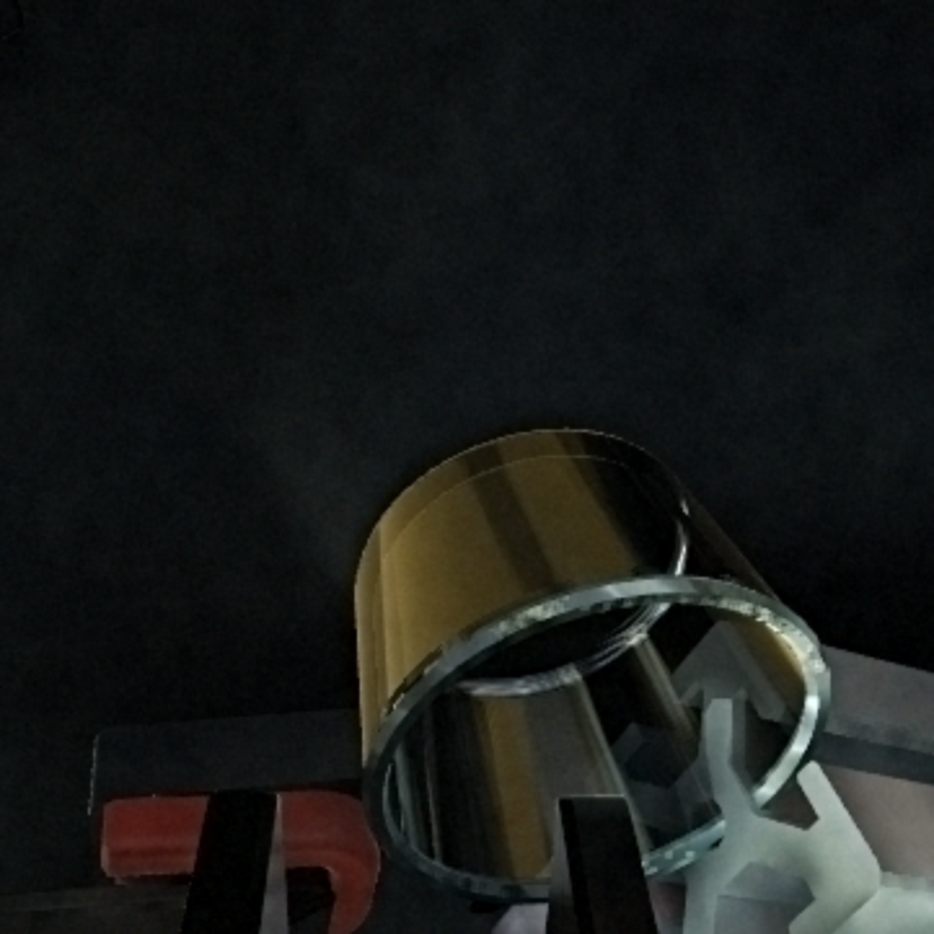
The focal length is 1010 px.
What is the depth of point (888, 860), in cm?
11.2
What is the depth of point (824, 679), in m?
0.117
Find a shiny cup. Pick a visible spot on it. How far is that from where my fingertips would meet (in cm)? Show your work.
Where the fingertips would meet: at (412, 858), depth ~ 10.3 cm
Shiny cup: at (544, 575), depth ~ 10.8 cm
Forward = object depth - fingertip depth = 10.8 - 10.3 = 0.5 cm
Right of the fingertips ~ 1.4 cm
Down from the fingertips ~ -2.8 cm
Total distance = sqrt(forward**2 + right**2 + down**2) = sqrt(0.5**2 + 1.4**2 + (-2.8)**2) = 3.2 cm
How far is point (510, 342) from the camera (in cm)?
12.7
